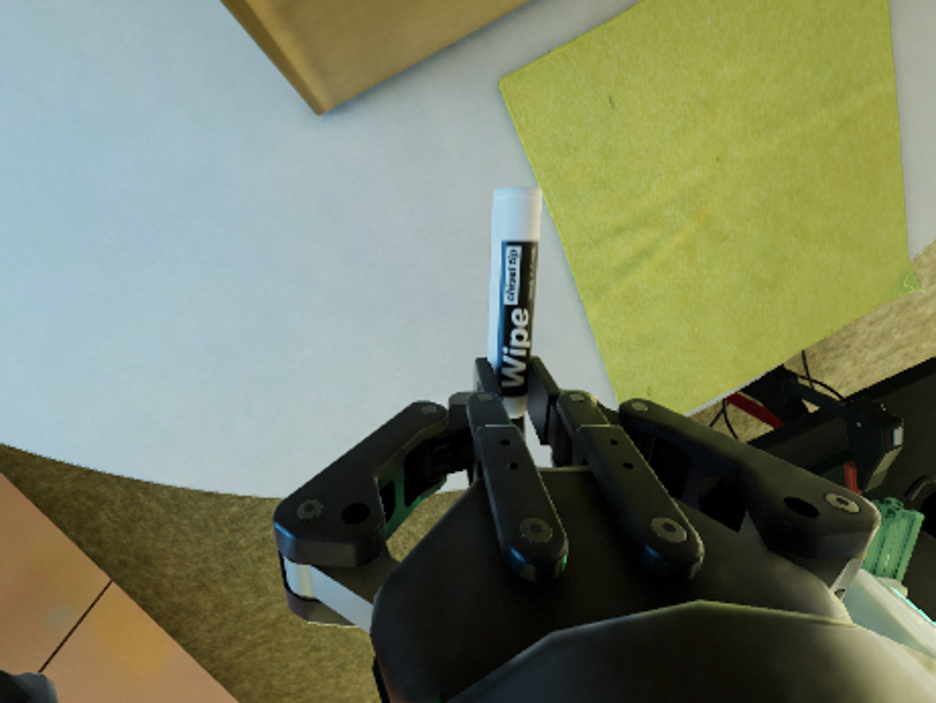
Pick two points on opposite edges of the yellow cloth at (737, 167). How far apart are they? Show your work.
Physical size ≈ 31.5 cm
Edge pixels: (558, 235), (897, 107)
Size in the image = √((897 − 558)² + (235 − 107)²) = 362 px
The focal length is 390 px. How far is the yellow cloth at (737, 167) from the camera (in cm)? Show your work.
Distance = focal length × physical size ÷ size in the image = 390 × 31.5 ÷ 362 = 33.9 cm
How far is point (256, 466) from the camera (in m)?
0.37
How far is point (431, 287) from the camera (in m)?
0.34
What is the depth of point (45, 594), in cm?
104.7
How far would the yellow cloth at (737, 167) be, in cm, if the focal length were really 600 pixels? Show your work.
Distance = focal length × physical size ÷ size in the image = 600 × 31.5 ÷ 362 = 52.2 cm
